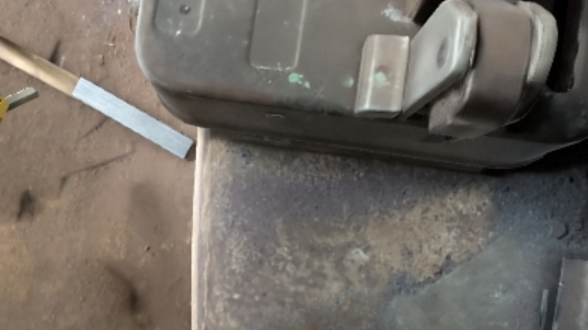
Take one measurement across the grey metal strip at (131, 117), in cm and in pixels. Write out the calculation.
Actual size ~ 15.3 cm
Endpoints: (76, 85), (189, 150)
Apparent size = sqrt((189 - 76)**2 + (150 - 85)**2) = 130 px
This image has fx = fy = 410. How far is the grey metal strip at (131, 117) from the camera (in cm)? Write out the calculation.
Depth = focal length * actual size / apparent size = 410 * 15.3 / 130 = 48.3 cm
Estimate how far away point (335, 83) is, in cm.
22.6
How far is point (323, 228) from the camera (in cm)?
29.6
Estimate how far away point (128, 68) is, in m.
0.465
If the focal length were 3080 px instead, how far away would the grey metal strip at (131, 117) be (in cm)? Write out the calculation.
Depth = focal length * actual size / apparent size = 3080 * 15.3 / 130 = 362.5 cm
